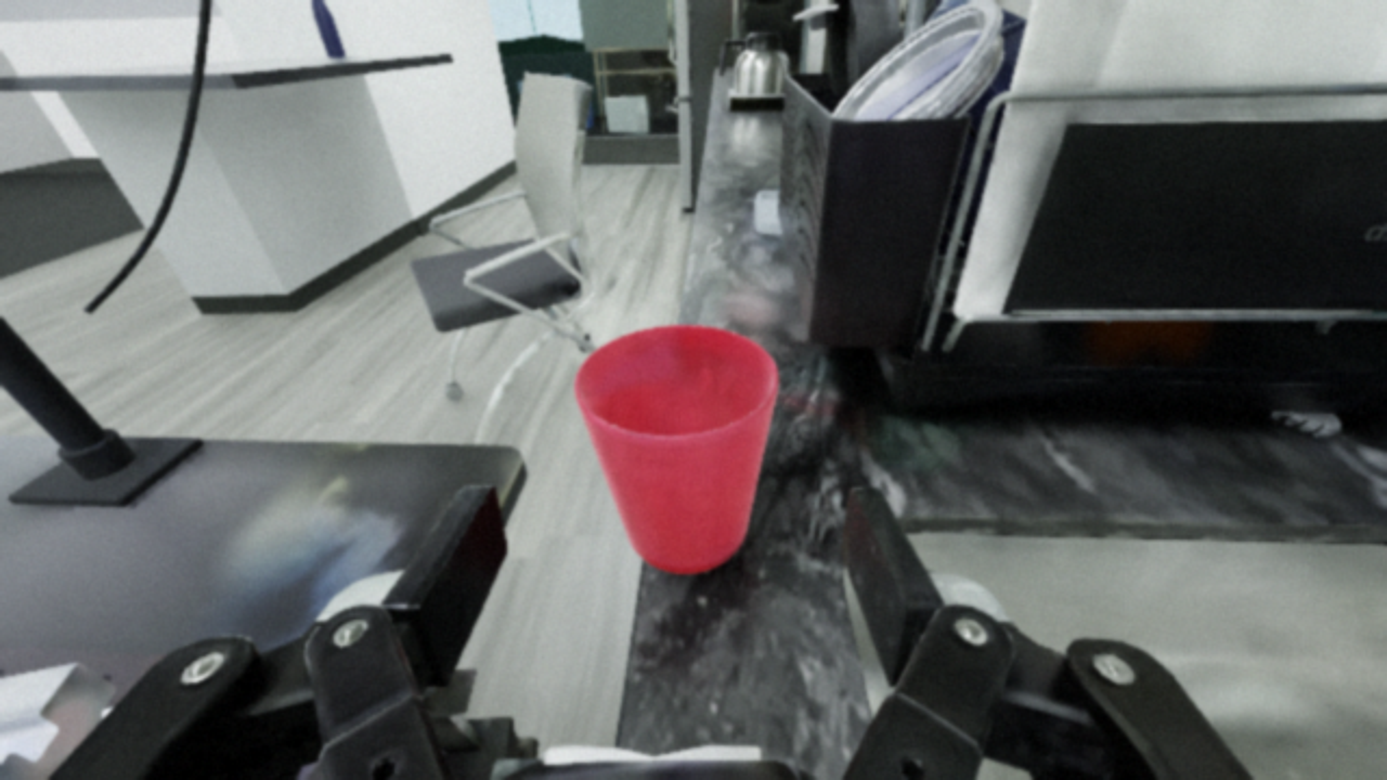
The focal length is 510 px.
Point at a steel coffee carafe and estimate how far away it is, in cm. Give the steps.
Position in the image: (763, 74)
Edges: (719, 63), (788, 63)
Size in the image = 788 - 719 = 69 px
Real size ≈ 20.6 cm
Depth = focal length · real size / size in the image = 510 · 20.6 / 69 = 152.3 cm
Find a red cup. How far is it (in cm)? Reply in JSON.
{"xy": [655, 449], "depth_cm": 16.4}
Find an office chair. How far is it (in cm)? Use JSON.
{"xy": [521, 278], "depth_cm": 140.7}
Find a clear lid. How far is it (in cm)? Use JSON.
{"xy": [958, 53], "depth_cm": 23.6}
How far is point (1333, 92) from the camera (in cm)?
19.4
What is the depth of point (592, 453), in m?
1.570
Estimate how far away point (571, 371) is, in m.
1.953
